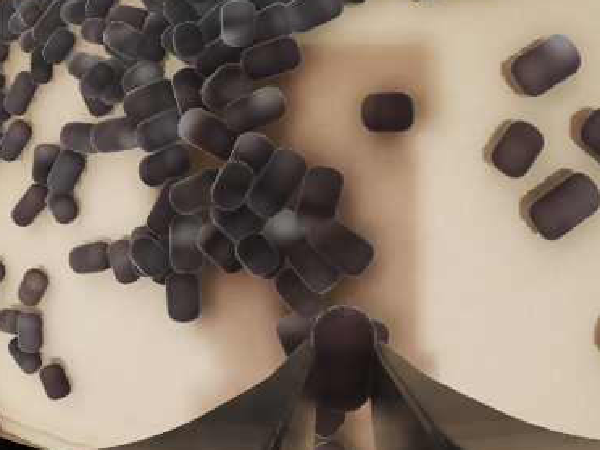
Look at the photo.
[request] Where along the depth axis is pixel (139, 204), counting from the camera?
[reply] about 23 cm
[request] closer one? pixel (294, 95) / pixel (57, 31)
[reply] pixel (294, 95)
[request] How far would I have to move to get from pixel (149, 29) to pixel (476, 265) in a straight line?
[reply] about 18 cm
